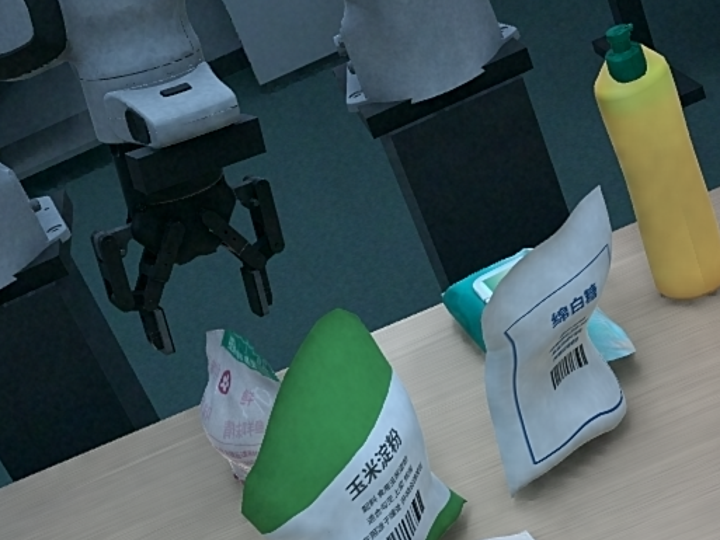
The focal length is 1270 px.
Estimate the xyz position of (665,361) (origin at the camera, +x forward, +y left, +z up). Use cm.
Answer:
(99.1, -23.4, -7.0)

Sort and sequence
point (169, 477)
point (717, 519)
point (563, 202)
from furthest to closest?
1. point (563, 202)
2. point (169, 477)
3. point (717, 519)

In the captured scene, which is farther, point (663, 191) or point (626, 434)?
point (663, 191)

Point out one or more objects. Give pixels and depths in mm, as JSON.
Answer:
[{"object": "yellow bottle", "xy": [691, 251], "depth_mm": 1026}]

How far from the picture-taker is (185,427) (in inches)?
46.34

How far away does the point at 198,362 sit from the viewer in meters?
2.915

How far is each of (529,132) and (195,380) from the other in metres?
1.705

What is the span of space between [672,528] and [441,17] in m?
0.580

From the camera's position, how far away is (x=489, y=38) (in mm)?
1262

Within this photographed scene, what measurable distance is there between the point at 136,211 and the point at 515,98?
0.484 metres

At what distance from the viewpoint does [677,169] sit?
998 millimetres

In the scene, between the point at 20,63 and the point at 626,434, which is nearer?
the point at 20,63

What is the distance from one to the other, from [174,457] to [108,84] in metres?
0.406

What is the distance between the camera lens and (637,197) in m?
1.021

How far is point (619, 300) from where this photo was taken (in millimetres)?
1090

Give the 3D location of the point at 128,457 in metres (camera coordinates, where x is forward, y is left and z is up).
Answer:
(1.167, 0.214, -0.174)

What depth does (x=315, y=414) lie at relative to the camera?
80.8 centimetres

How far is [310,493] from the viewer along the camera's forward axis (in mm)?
802
